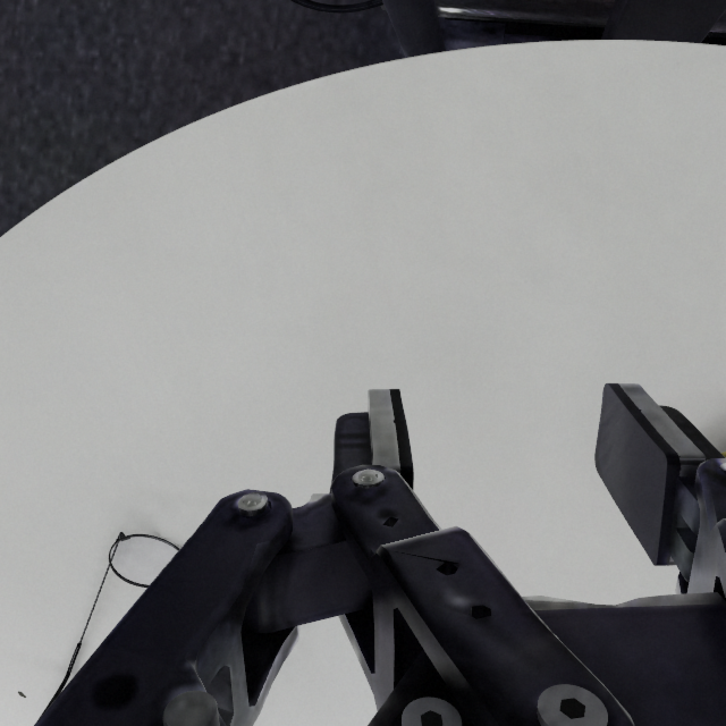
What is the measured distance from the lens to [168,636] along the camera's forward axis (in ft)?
0.297

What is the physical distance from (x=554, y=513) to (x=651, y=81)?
0.243 metres

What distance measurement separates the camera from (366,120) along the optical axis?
0.441 meters

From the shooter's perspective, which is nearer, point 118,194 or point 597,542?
point 597,542

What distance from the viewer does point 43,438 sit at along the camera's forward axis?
1.616 feet

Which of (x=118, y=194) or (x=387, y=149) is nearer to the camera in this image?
(x=387, y=149)

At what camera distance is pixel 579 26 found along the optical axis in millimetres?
1011

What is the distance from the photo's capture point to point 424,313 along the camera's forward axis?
442 millimetres

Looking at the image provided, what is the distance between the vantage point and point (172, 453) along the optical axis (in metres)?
0.476

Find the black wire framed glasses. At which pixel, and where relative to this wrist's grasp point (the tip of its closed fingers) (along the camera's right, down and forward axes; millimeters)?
[149, 560], offset (-158, 105, 286)

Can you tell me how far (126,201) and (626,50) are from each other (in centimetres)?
30.2

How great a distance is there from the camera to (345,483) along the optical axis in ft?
0.397

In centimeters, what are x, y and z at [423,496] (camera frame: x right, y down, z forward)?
(3.6, 7.8, 44.9)

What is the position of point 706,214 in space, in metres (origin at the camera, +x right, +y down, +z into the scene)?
(0.184, -0.079, 0.411)

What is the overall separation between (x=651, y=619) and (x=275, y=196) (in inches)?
15.47

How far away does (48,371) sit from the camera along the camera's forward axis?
1.604 ft

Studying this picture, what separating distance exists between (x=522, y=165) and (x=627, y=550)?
0.224 m

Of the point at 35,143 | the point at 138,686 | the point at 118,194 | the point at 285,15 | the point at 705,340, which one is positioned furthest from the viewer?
the point at 35,143
